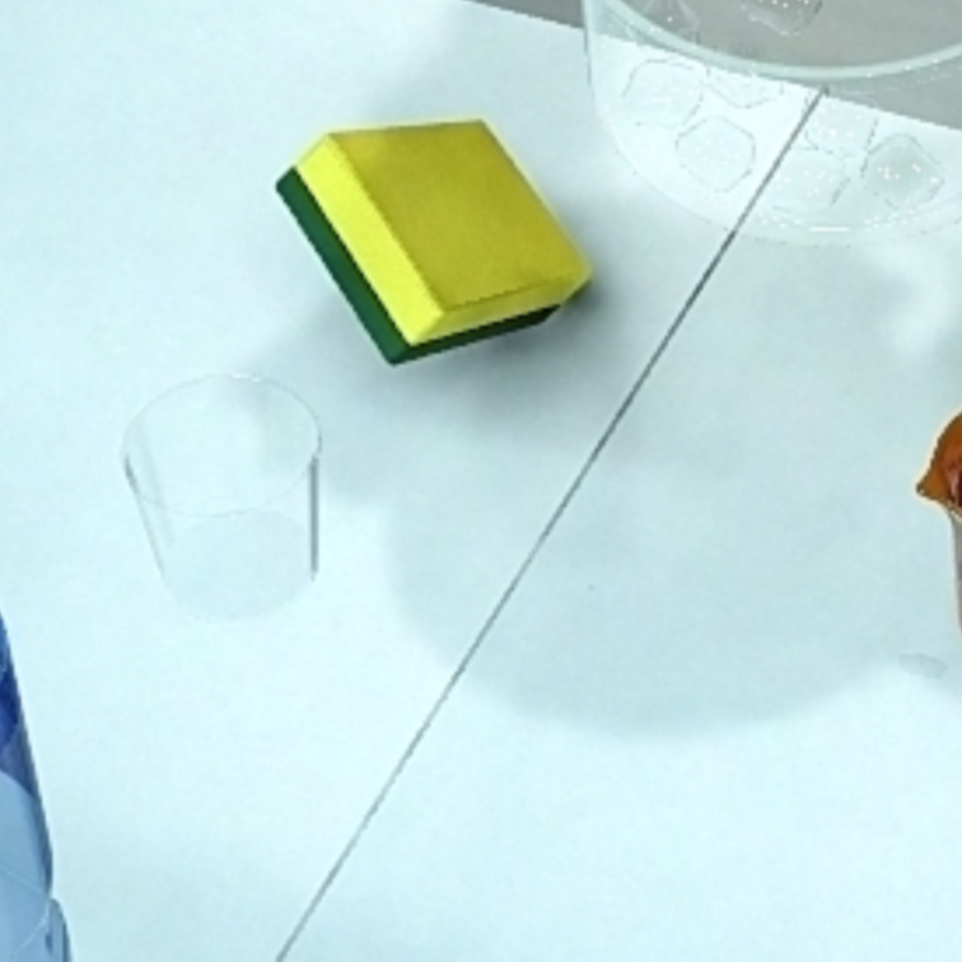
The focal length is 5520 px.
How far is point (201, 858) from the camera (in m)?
1.55
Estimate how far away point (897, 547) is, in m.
1.63
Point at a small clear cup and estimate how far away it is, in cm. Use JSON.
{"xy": [211, 529], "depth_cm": 158.6}
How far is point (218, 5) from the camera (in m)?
1.83
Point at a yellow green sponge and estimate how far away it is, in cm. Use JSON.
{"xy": [400, 211], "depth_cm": 163.3}
